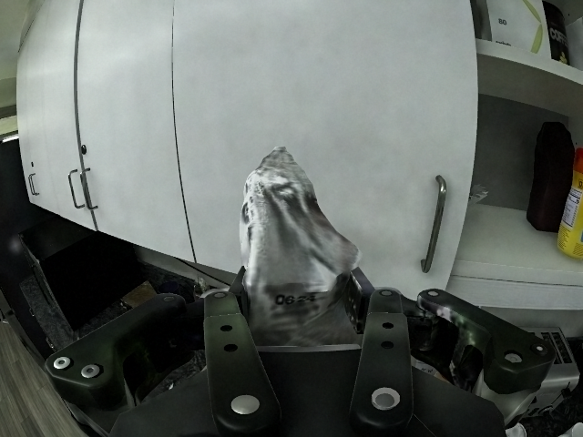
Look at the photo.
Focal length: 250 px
Operator: Please tell me the depth of the door near column 36, row 149 as seen from the camera. Report lengths in millimetres. Just the number.
Robot: 684
Operator: From the camera, how far is pixel column 56, row 182? Report lengths in millimetres. Just the number.
Robot: 637
Operator: How far from the camera would you say pixel column 392, row 296 is? Report lengths in millimetres. Just the number.
Robot: 87
Operator: Which of the two, pixel column 257, row 249 or pixel column 393, row 50, is further from the camera?
Robot: pixel column 393, row 50
